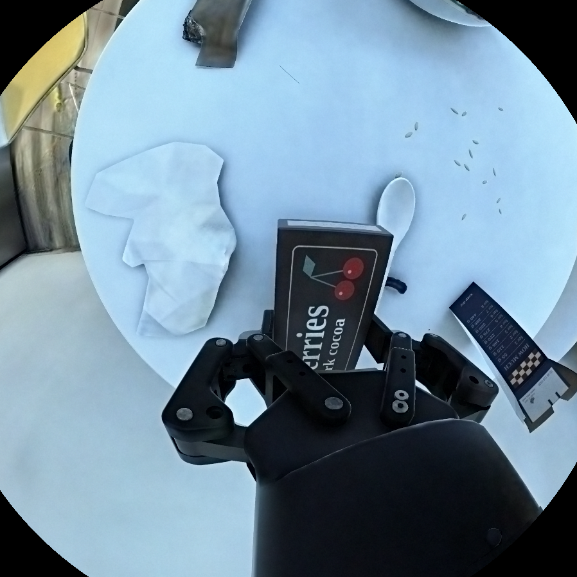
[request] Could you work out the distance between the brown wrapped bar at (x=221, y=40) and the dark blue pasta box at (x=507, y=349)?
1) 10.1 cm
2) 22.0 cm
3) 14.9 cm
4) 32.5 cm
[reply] 4
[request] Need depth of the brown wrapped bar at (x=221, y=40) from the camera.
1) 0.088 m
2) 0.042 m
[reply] 1
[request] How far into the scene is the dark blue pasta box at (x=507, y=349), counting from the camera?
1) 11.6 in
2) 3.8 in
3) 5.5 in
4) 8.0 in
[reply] 3
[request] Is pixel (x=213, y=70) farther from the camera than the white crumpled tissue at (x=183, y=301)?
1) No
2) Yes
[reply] 1
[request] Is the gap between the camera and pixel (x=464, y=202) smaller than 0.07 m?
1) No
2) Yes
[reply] 1
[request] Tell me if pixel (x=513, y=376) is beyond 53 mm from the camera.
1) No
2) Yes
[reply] 2
